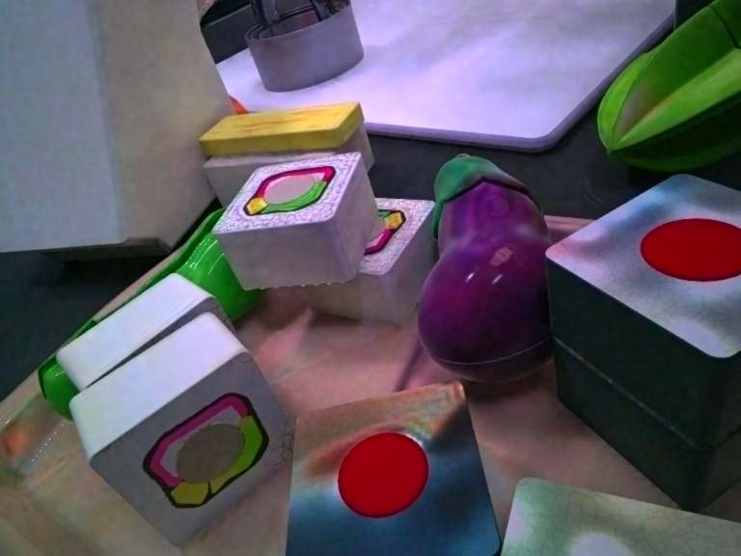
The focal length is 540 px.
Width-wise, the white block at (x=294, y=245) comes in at 50 millimetres.
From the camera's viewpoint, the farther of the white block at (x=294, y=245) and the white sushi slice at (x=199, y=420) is the white block.
